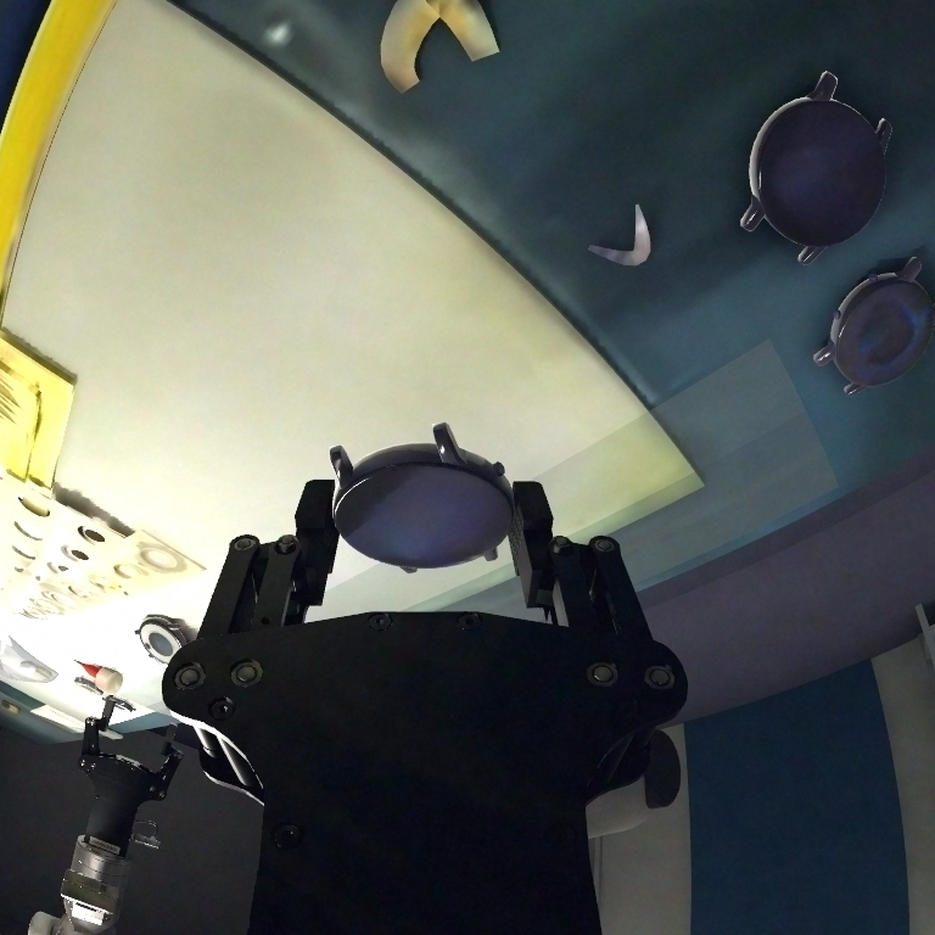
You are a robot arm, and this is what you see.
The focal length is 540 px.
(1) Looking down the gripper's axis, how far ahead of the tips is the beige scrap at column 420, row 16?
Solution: About 1.2 inches along the axis.
